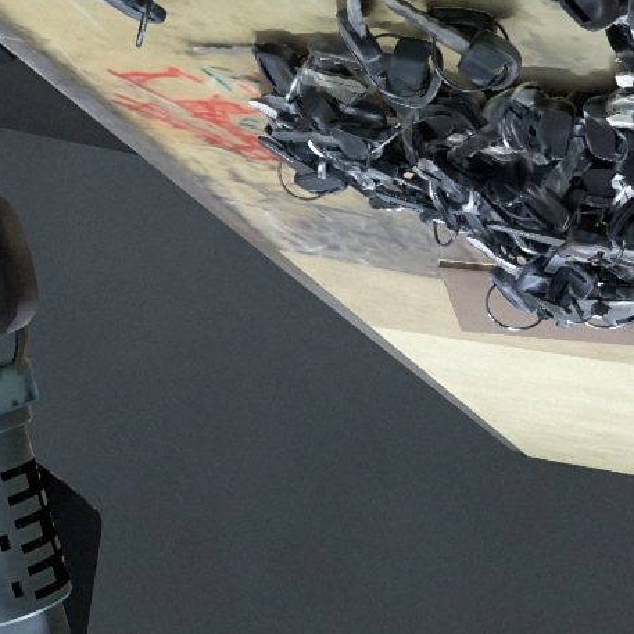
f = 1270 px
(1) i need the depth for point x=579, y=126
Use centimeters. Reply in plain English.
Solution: Point x=579, y=126 lies at roughly 48.3 centimeters from the camera.
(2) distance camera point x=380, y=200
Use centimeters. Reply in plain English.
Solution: Point x=380, y=200 is at a depth of 61.7 centimeters.
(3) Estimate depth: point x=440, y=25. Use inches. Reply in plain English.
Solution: Seen from the camera, point x=440, y=25 lies at a depth of 17.1 inches.
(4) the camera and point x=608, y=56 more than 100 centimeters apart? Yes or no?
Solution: no
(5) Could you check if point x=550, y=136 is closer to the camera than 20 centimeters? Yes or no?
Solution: no
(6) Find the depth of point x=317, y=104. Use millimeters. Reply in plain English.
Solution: The camera sees point x=317, y=104 at a depth of 516 millimeters.
